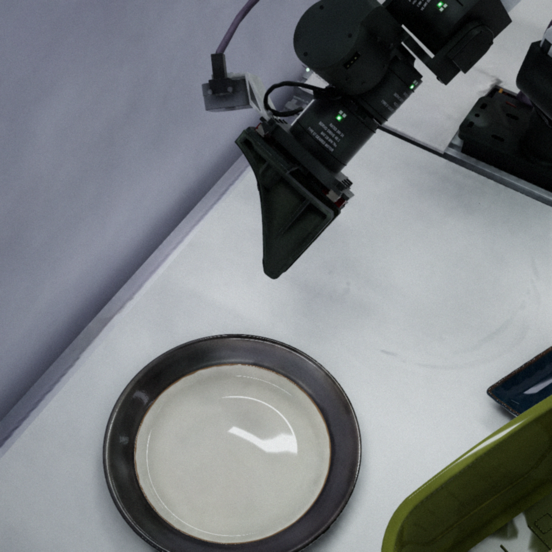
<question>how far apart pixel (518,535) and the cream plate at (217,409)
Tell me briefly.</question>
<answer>That's roughly 29.0 cm.</answer>
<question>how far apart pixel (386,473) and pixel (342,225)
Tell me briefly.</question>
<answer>That's roughly 29.1 cm.</answer>
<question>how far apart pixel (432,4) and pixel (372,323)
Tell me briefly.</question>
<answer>That's roughly 33.2 cm.</answer>
